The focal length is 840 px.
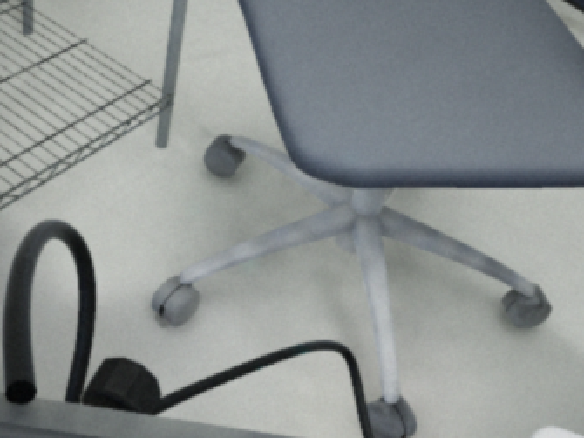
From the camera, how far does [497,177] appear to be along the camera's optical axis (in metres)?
1.015

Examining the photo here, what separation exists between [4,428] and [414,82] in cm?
101.4

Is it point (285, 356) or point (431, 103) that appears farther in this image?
point (431, 103)

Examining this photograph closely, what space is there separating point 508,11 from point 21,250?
1206 mm

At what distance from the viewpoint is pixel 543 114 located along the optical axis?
3.536 ft

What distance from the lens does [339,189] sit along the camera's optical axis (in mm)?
1391

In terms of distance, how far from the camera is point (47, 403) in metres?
0.113

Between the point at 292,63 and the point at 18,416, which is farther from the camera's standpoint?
the point at 292,63

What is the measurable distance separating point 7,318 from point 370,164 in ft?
2.796

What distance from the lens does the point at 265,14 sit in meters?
1.132

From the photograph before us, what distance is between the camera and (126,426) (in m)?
0.104

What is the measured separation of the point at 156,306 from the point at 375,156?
1.635ft

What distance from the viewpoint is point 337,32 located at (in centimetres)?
112.2

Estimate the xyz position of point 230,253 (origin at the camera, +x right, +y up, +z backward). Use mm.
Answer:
(-95, -54, -1298)

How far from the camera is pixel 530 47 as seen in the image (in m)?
1.188

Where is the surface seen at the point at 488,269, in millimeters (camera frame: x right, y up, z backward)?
(319, -83, -1397)

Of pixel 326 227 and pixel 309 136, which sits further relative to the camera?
pixel 326 227
